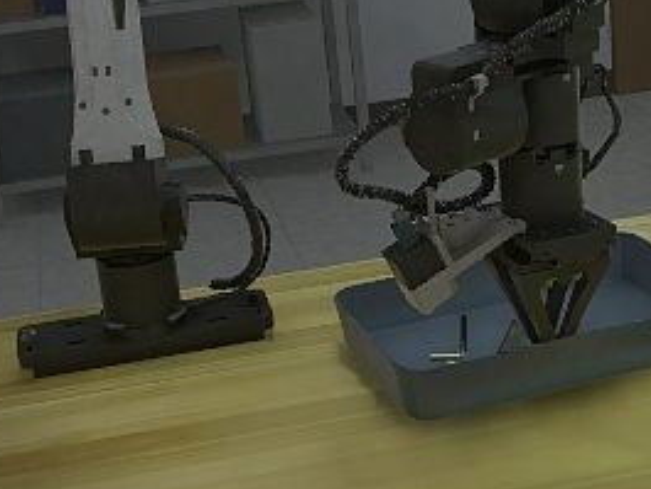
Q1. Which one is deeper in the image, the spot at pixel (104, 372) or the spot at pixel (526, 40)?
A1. the spot at pixel (104, 372)

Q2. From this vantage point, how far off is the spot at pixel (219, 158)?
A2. 115.3 centimetres

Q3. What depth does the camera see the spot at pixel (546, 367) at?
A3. 102.9 centimetres

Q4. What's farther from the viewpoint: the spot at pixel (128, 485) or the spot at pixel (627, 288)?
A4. the spot at pixel (627, 288)

